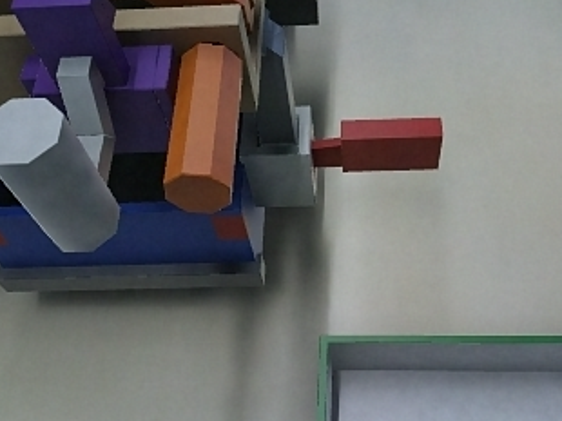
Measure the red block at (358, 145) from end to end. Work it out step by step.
Physical size: about 4.6 cm
Opposite edges: (311, 147), (441, 143)
Size in pixels = sqrt((441 - 311)^2 + (147 - 143)^2) = 130 px
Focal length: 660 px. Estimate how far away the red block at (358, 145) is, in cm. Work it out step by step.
Depth = focal length * physical size / size in pixels = 660 * 4.6 / 130 = 23.4 cm
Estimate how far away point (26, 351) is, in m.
0.269
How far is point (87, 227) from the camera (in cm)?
13.3
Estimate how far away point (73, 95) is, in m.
0.140
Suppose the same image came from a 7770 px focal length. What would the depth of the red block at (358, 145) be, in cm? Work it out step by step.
Depth = focal length * physical size / size in pixels = 7770 * 4.6 / 130 = 274.9 cm
